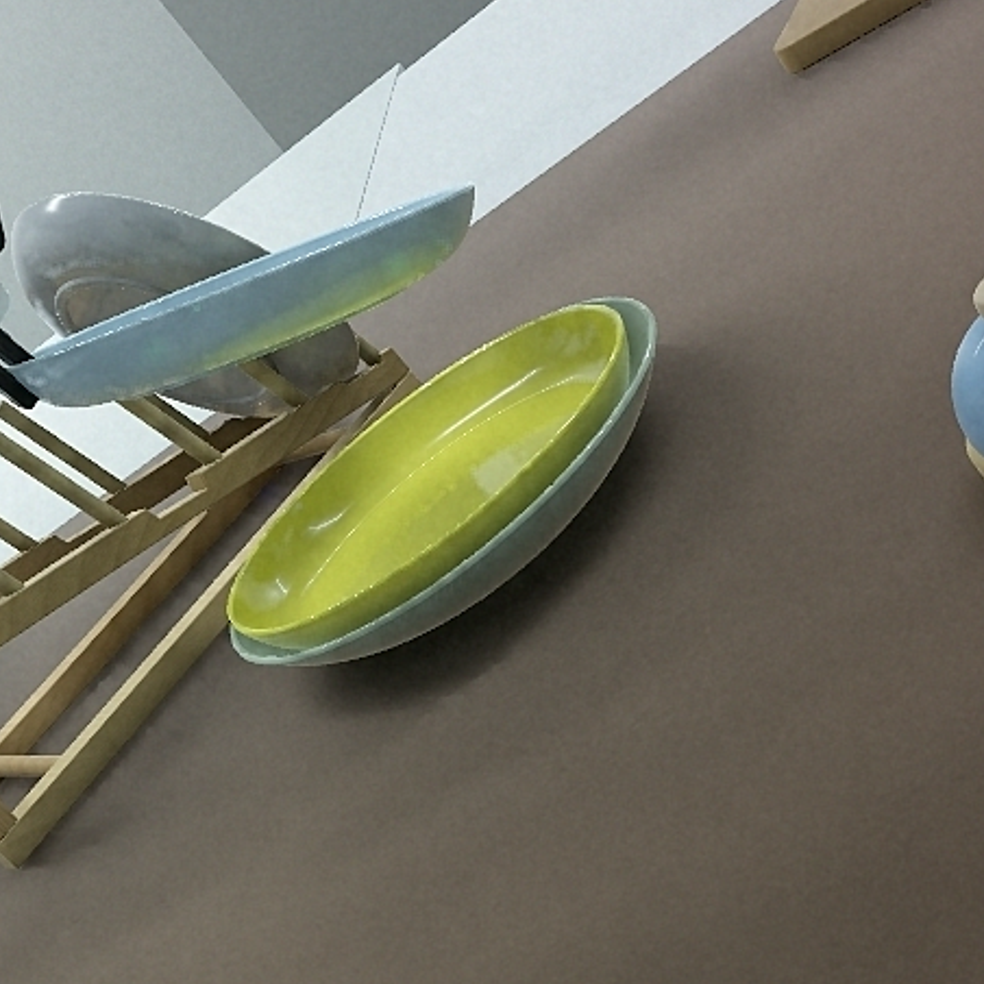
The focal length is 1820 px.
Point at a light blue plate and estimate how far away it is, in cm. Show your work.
Location: (338, 266)
Opposite edges: (37, 396), (469, 223)
Span in pixels = sqrt((469 - 37)^2 + (396 - 223)^2) = 465 px
Real span: about 15.9 cm
Depth = focal length * real span / span in pixels = 1820 * 15.9 / 465 = 62.2 cm
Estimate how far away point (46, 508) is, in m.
1.29
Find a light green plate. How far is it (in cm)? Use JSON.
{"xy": [495, 567], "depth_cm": 58.9}
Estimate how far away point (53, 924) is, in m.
0.66
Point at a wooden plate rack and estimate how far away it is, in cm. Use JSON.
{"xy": [51, 582], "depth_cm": 76.0}
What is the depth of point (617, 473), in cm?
63.9
